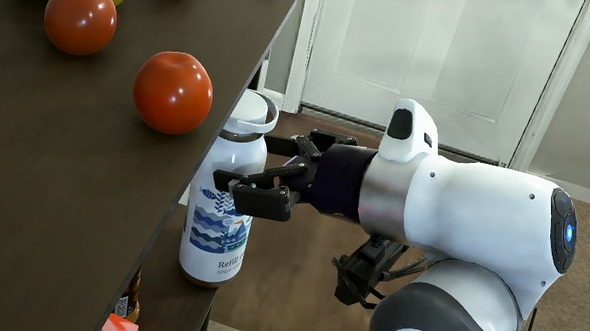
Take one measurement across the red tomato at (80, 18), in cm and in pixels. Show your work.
Actual span ≈ 5.5 cm
Edge pixels: (44, 18), (116, 18)
Span in the image = 116 - 44 = 72 px
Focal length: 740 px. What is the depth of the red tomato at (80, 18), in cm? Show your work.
Distance from the camera = focal length × actual span / span in the image = 740 × 5.5 / 72 = 56.5 cm
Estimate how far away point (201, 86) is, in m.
0.53
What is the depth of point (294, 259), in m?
2.52
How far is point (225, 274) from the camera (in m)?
0.88
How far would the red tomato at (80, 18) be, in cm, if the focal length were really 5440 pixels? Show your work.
Distance from the camera = focal length × actual span / span in the image = 5440 × 5.5 / 72 = 415.6 cm
